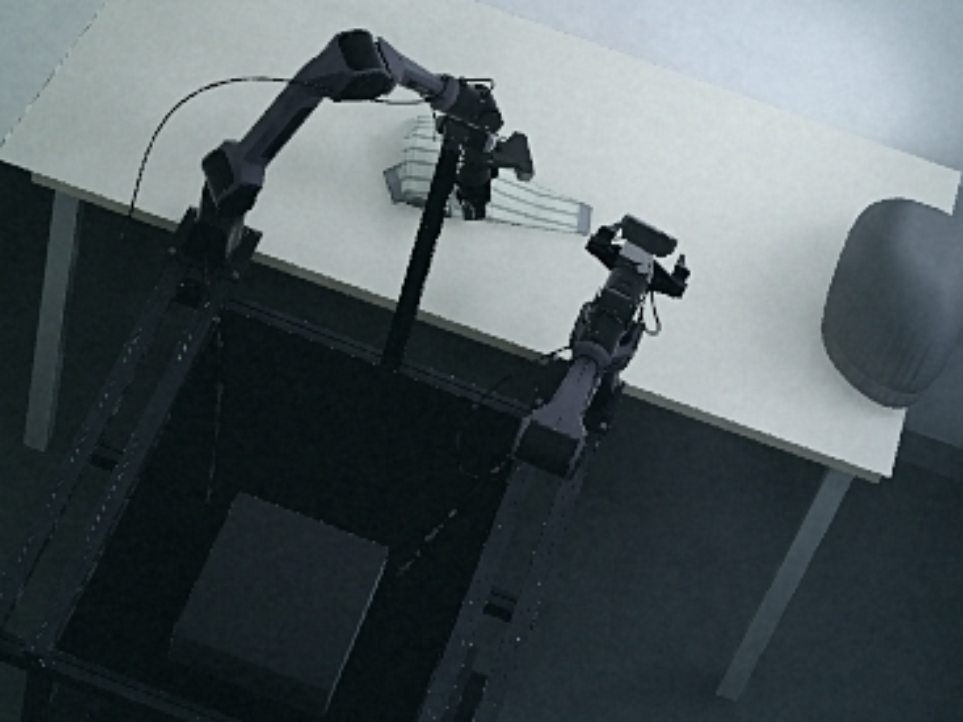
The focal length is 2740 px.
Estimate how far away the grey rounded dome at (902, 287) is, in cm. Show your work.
True size ≈ 31.7 cm
Edges: (866, 396), (930, 204)
Size in pixels = √((930 − 866)² + (396 − 204)²) = 202 px
Distance from the camera = focal length × true size ÷ size in pixels = 2740 × 31.7 ÷ 202 = 430.0 cm
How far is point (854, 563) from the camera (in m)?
5.073
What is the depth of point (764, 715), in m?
4.822
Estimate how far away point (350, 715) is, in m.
3.783
